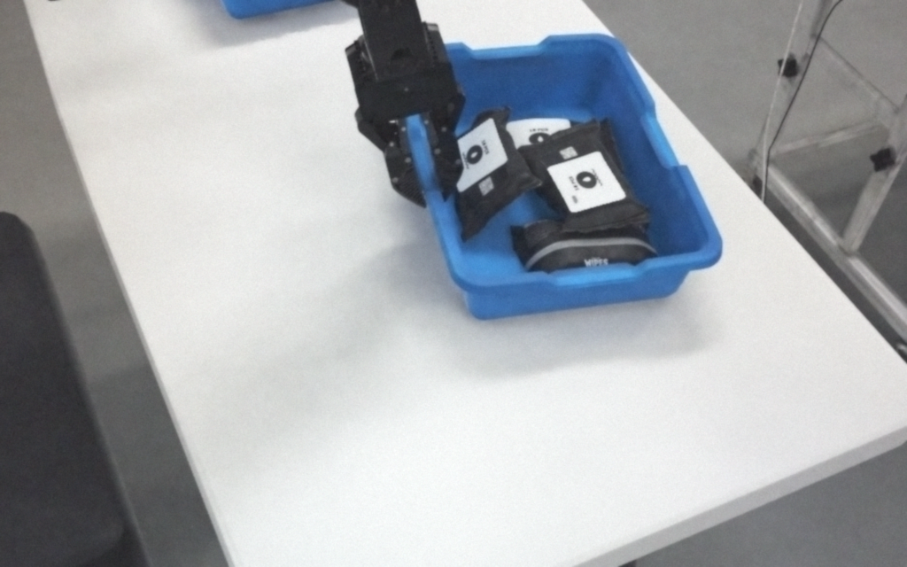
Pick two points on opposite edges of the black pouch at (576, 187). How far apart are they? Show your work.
Real size ≈ 7.6 cm
Opposite edges: (545, 205), (616, 166)
Size in the image = √((616 − 545)² + (205 − 166)²) = 81 px
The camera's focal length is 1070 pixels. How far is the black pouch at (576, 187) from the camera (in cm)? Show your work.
Distance = focal length × real size ÷ size in the image = 1070 × 7.6 ÷ 81 = 100.4 cm
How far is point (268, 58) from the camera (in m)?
1.158
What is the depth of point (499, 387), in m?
0.893
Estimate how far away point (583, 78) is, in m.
1.111
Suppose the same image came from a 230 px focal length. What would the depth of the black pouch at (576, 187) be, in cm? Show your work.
Distance = focal length × real size ÷ size in the image = 230 × 7.6 ÷ 81 = 21.6 cm
